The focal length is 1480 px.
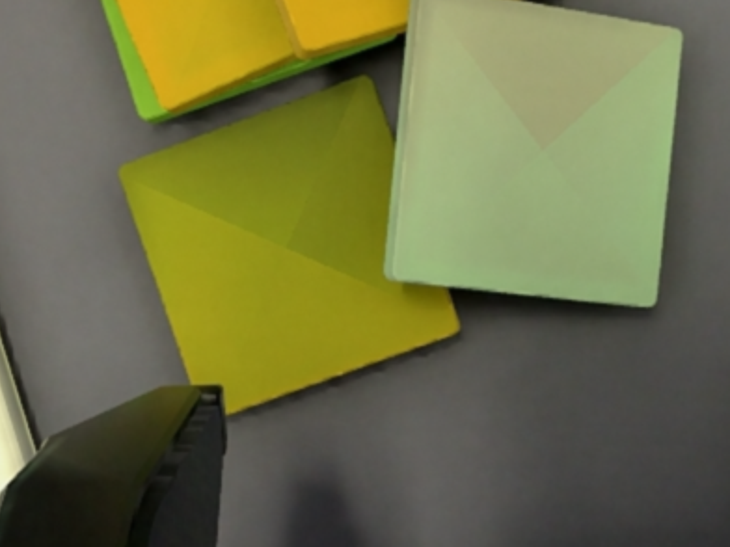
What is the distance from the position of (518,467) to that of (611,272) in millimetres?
22

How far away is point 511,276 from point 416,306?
0.037ft

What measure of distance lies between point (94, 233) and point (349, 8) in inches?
1.43

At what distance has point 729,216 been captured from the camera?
14.2 centimetres

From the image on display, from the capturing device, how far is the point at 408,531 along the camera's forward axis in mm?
145

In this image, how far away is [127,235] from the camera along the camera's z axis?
0.491ft

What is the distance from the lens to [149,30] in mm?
143

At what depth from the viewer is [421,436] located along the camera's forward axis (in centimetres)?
14.5

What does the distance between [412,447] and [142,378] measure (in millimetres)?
28

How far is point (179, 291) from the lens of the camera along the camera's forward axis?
145 millimetres

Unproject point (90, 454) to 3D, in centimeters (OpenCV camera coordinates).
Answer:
(-1.6, 1.1, 8.6)

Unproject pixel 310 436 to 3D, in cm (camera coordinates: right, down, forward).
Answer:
(-0.5, 1.6, 14.7)

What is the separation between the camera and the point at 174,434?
9.3 centimetres

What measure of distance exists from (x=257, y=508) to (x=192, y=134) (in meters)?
0.038

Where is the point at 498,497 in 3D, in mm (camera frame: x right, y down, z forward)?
(13, 22, 144)

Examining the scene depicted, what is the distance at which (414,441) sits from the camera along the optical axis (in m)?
0.145

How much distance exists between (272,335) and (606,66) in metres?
0.041

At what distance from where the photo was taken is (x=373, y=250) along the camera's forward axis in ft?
0.468
